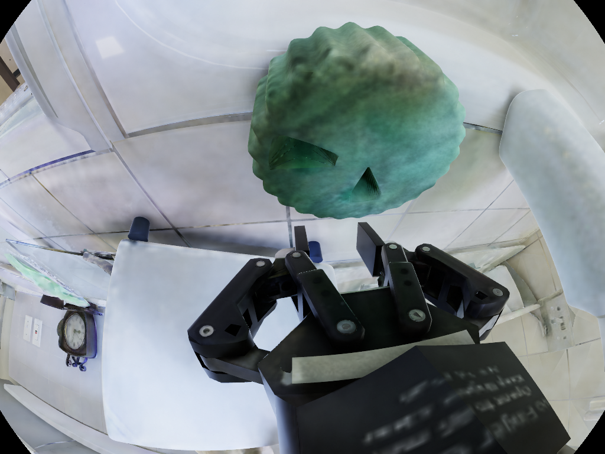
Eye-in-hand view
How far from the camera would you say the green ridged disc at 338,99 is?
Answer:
Judging by eye, the green ridged disc at 338,99 is 70 millimeters from the camera.
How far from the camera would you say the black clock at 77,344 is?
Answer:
Judging by eye, the black clock at 77,344 is 477 millimeters from the camera.
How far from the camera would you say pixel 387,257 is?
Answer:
Judging by eye, pixel 387,257 is 116 millimeters from the camera.
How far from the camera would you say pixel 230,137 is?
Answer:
Judging by eye, pixel 230,137 is 131 millimeters from the camera.
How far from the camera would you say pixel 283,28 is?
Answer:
Judging by eye, pixel 283,28 is 103 millimeters from the camera.
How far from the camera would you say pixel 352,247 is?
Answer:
Judging by eye, pixel 352,247 is 281 millimeters from the camera.
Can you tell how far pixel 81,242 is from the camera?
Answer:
From where the picture was taken, pixel 81,242 is about 221 millimeters away.
